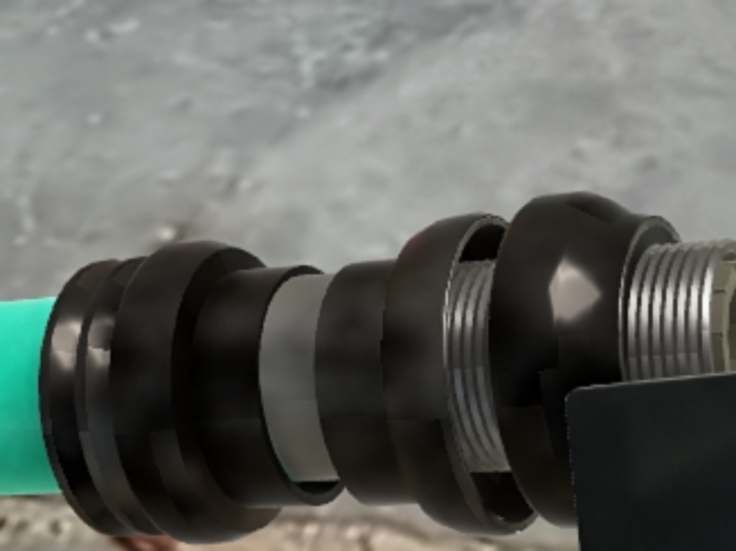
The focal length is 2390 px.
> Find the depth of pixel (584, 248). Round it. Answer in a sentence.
I'd estimate 27 cm.
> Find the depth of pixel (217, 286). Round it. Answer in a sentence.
I'd estimate 29 cm.
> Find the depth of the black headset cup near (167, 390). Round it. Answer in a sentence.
I'd estimate 28 cm.
